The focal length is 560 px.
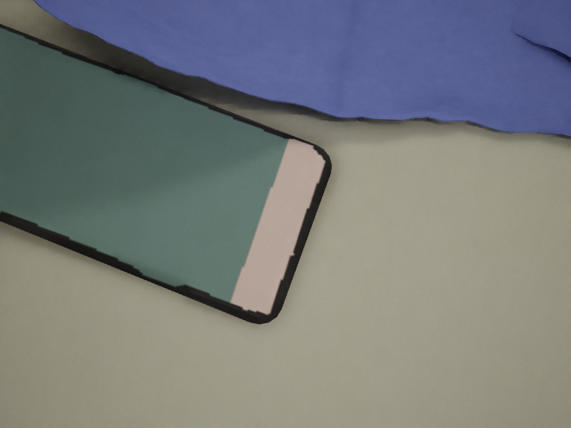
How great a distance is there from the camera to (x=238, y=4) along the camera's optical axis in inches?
8.00

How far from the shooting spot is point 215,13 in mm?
198

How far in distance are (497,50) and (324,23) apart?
76 mm

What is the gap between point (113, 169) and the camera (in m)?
0.22

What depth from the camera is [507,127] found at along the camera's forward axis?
0.23m

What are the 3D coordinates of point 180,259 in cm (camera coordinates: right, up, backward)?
(-4.0, -1.7, -21.0)

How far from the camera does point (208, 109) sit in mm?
223

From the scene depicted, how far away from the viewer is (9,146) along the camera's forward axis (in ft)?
0.71

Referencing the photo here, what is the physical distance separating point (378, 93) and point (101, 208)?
119 mm

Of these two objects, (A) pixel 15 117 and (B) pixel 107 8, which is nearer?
(B) pixel 107 8

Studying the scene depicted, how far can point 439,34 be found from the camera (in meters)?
0.24

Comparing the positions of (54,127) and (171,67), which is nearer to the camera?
(171,67)

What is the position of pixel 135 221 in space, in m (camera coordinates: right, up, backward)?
(-0.057, -0.003, -0.213)

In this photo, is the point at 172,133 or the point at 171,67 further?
the point at 172,133

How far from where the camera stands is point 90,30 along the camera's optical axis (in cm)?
16.8

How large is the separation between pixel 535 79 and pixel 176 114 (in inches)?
5.89

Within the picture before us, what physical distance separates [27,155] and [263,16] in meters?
0.11
